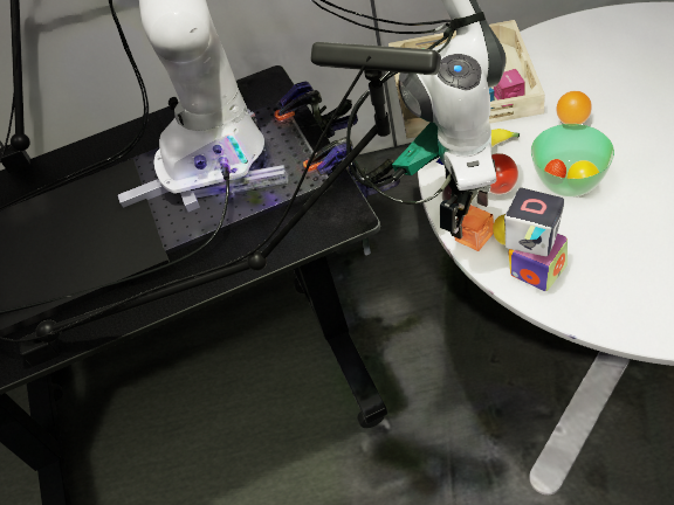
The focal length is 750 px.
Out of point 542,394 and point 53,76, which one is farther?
point 53,76

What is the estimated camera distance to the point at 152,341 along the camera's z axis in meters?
2.32

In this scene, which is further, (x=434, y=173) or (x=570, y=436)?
(x=570, y=436)

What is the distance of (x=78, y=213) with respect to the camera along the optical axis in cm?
154.0

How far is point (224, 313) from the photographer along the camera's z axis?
2.34 m

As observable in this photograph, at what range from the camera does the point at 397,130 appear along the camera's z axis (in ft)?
8.61

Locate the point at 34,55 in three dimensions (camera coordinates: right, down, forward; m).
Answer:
(-0.876, -0.572, 2.216)

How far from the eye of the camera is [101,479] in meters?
2.05

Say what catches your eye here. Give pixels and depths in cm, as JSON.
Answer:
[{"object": "multicoloured block", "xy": [547, 270], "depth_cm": 124.7}, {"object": "toy orange", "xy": [568, 104], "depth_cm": 150.2}, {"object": "green bowl", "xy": [598, 153], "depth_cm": 142.8}]

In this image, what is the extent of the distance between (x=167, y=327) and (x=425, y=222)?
88.3 centimetres

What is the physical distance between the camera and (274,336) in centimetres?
225.5

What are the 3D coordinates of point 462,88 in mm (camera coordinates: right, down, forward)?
(186, -244, 1100)

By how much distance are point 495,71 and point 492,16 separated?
123.2 centimetres

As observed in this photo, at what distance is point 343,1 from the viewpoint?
222.2cm

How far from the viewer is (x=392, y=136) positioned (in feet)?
8.67

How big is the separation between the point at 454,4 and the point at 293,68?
1.25 meters

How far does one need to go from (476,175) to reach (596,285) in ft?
1.03

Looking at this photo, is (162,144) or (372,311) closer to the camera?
(162,144)
